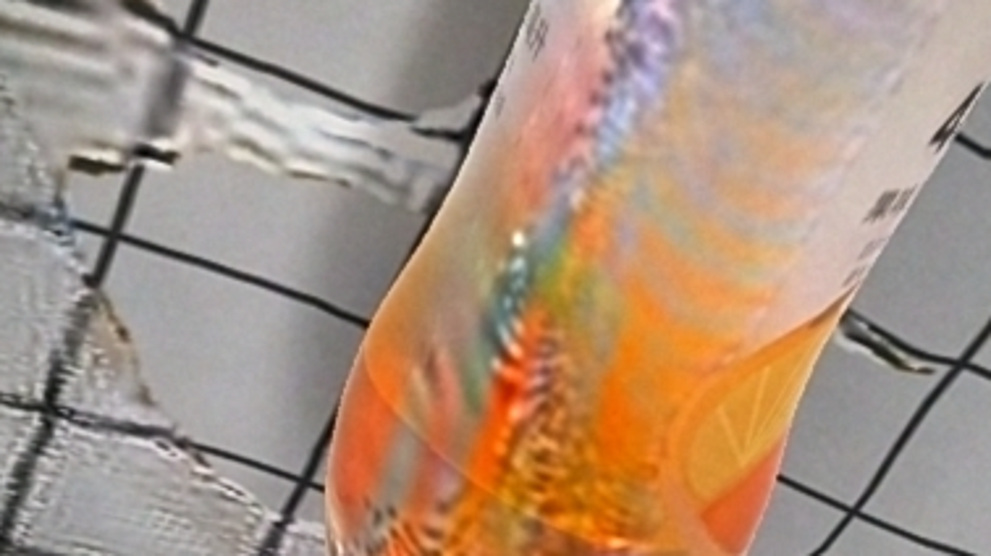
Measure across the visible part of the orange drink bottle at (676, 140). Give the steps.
Real size: about 5.3 cm
Edges: (503, 68), (893, 230)
Size in pixels = sqrt((893 - 503)^2 + (230 - 68)^2) = 422 px
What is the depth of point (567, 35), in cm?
16.8
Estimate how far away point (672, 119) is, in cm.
15.9
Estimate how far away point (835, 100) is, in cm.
15.5
